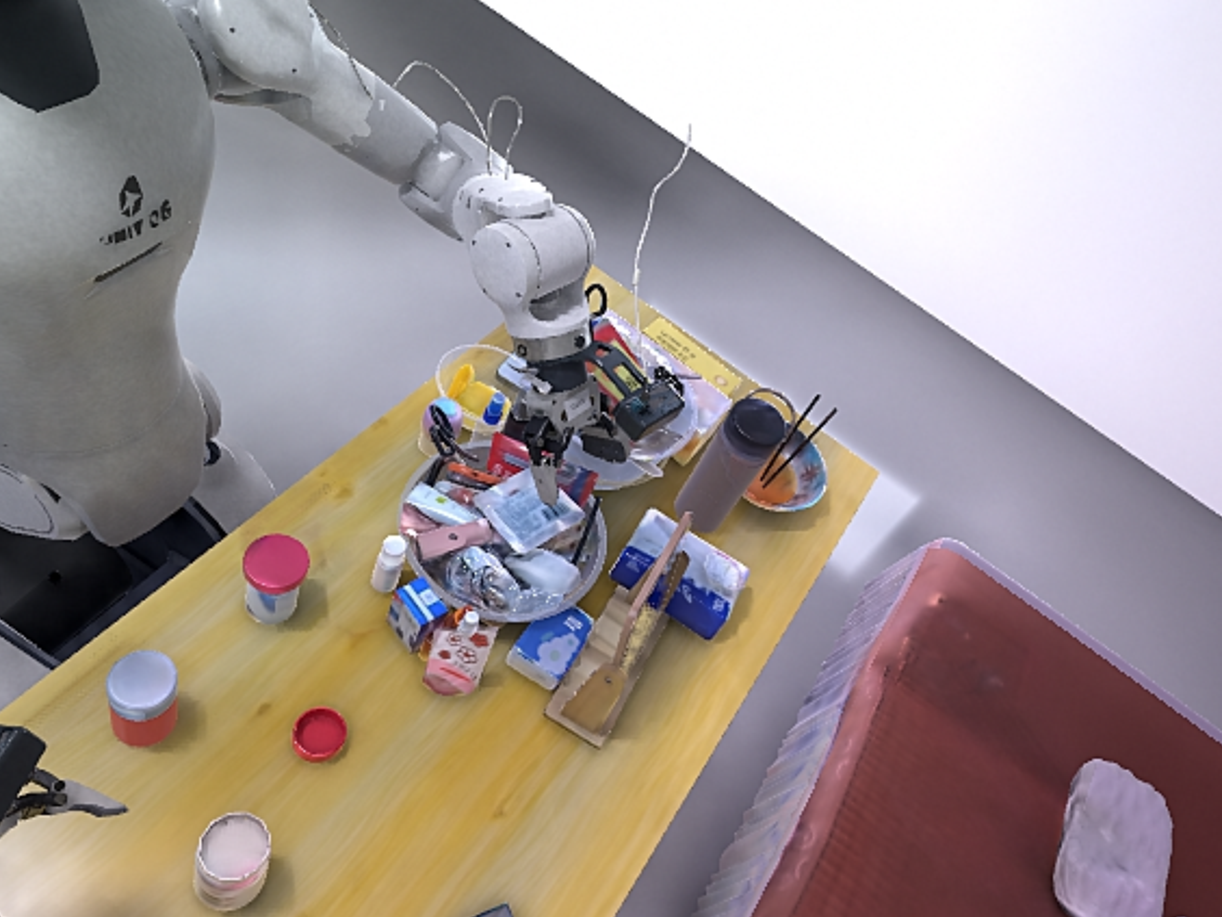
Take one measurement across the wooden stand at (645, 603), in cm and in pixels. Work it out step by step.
Physical size ~ 27.5 cm
Edges: (570, 732), (691, 526)
Apparent size = sqrt((691 - 570)**2 + (732 - 526)**2) = 239 px
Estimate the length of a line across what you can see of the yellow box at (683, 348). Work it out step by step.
Physical size ~ 16.3 cm
Edges: (650, 324), (736, 388)
Apparent size = sqrt((736 - 650)**2 + (388 - 324)**2) = 107 px
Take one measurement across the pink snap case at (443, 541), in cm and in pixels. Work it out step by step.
Physical size ~ 8.7 cm
Edges: (416, 549), (491, 529)
Apparent size = sqrt((491 - 416)**2 + (549 - 529)**2) = 78 px
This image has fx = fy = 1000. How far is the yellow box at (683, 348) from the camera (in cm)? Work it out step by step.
Distance = focal length * physical size / apparent size = 1000 * 16.3 / 107 = 152.3 cm
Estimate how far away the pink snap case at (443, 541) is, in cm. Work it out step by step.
Distance = focal length * physical size / apparent size = 1000 * 8.7 / 78 = 111.5 cm
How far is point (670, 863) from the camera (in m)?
1.770
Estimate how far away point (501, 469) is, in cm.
125.1
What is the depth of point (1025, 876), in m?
1.514
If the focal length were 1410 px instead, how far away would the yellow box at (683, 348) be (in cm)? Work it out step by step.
Distance = focal length * physical size / apparent size = 1410 * 16.3 / 107 = 214.8 cm
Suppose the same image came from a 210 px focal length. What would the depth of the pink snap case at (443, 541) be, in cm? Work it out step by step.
Distance = focal length * physical size / apparent size = 210 * 8.7 / 78 = 23.4 cm
